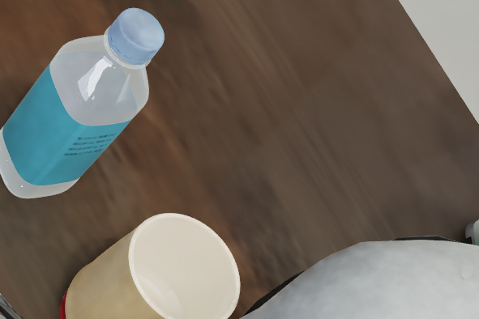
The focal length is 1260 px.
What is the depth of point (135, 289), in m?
0.753
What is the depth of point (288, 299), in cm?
50.3
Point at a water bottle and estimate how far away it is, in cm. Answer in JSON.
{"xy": [85, 78], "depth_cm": 75.1}
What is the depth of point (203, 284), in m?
0.829
